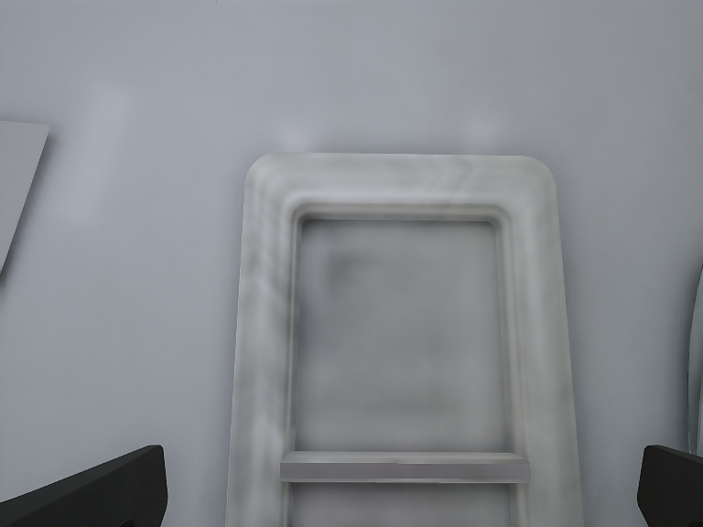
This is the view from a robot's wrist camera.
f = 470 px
Along the viewing direction, how far away is the point at (x=577, y=321)?
1. 28.4 centimetres
2. 3.0 centimetres
3. 13.4 centimetres
4. 6.3 centimetres
Answer: 3.
Tell me the distance from the viewpoint to the point at (x=605, y=209).
1. 6.8 centimetres
2. 14.0 centimetres
Answer: 2.
I'm trying to figure out if the point at (x=234, y=452) or the point at (x=220, y=257) is closer to the camera. Which?
1. the point at (x=234, y=452)
2. the point at (x=220, y=257)
Answer: 1.
The point at (x=213, y=210) is how far from the camera?
1. 4.0 centimetres
2. 2.1 centimetres
3. 13.9 centimetres
4. 7.4 centimetres
Answer: 3.
depth from camera for the point at (x=313, y=328)
1. 25.1 centimetres
2. 11.6 centimetres
Answer: 2.
